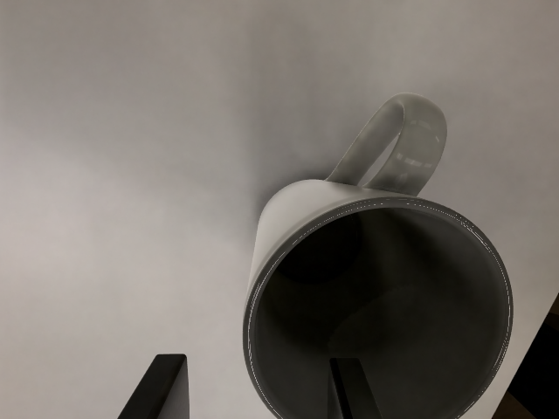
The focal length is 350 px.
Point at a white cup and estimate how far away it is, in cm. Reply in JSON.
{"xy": [364, 274], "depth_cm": 20.4}
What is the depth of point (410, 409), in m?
0.123
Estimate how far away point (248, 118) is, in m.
0.216
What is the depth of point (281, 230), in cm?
11.2
